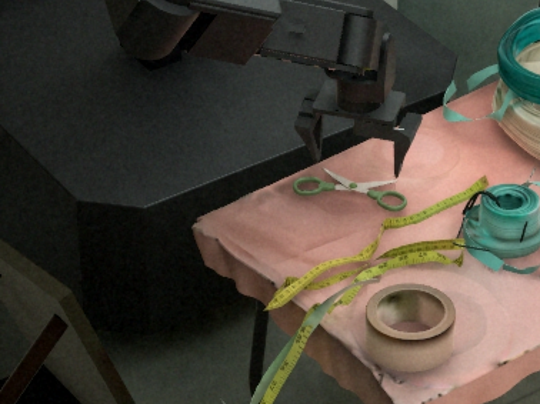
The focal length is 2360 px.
breadth of the brown tape roll seen at (397, 299) (cm) = 10
